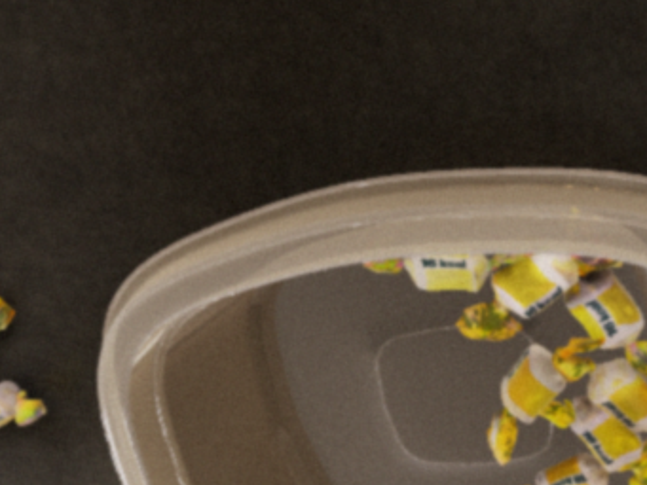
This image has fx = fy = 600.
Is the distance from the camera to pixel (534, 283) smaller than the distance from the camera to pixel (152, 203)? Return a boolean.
True
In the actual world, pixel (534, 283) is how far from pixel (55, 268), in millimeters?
165 mm.
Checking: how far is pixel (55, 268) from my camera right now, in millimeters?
227 mm.
